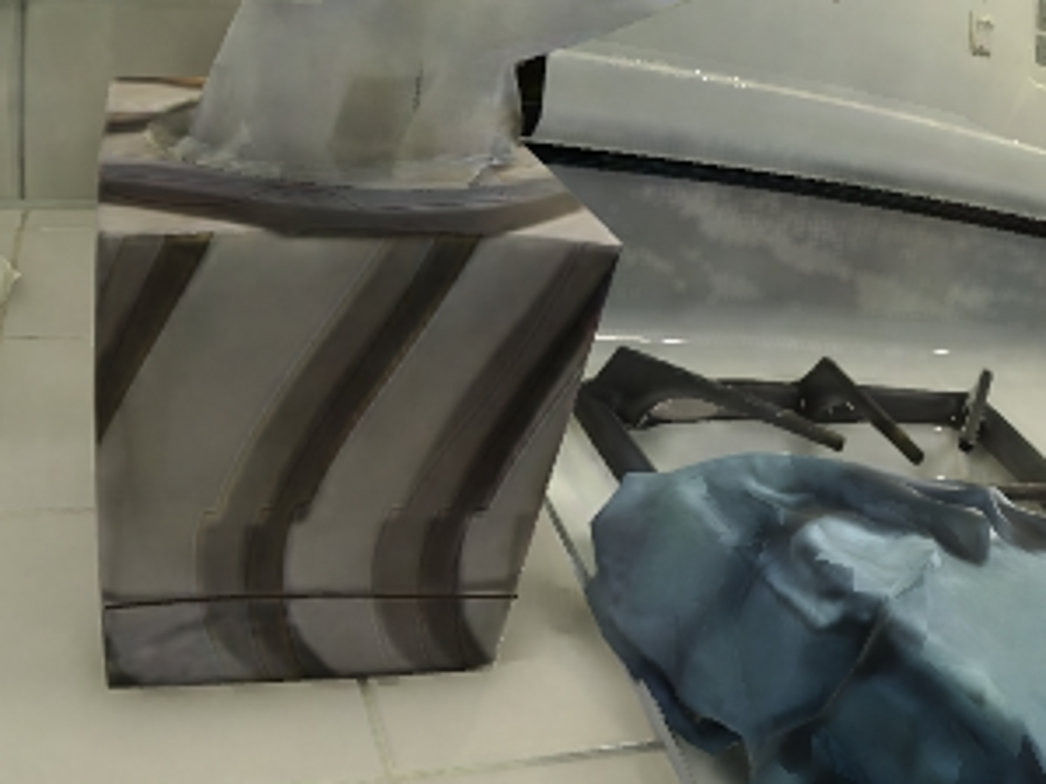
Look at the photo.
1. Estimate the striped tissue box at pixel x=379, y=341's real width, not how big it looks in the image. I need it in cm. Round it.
11 cm
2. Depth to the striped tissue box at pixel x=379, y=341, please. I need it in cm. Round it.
22 cm
